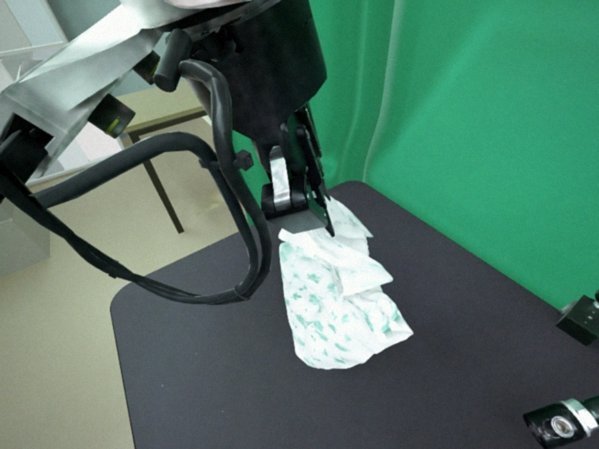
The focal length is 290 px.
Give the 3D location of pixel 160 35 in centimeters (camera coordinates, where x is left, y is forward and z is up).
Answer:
(7.0, 14.5, 9.5)

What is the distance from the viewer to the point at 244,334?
0.524 m

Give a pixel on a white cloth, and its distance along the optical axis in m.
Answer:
[330,330], 0.297 m

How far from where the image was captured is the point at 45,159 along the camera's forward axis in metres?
0.119

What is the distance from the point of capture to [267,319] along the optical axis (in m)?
0.542

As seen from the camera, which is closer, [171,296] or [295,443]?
[171,296]

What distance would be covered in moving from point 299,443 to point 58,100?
1.539 ft

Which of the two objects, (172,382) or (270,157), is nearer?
(270,157)

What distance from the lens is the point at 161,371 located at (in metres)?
0.487

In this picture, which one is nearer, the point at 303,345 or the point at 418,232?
the point at 303,345

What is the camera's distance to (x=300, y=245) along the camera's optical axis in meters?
0.267

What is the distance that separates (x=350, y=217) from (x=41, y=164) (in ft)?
0.768

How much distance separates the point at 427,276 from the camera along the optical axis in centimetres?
58.9

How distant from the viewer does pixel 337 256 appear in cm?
24.5

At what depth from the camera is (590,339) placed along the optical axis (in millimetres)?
460

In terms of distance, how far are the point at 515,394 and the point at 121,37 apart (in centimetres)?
60.3

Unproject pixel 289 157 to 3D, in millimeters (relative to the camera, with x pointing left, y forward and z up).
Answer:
(5, 160, 38)

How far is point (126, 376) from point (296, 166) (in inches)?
20.37
